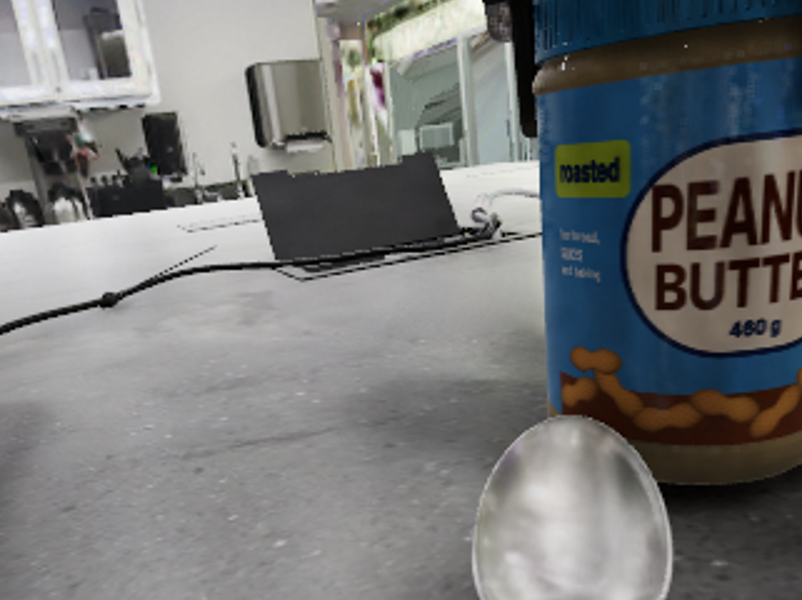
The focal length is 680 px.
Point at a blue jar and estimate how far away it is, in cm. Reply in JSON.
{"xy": [733, 341], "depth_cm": 15.6}
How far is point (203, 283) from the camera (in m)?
0.570
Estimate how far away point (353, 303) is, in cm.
43.3
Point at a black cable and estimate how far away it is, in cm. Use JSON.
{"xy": [163, 278], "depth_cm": 54.7}
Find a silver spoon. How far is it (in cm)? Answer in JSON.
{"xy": [608, 518], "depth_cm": 14.4}
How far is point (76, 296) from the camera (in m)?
0.583
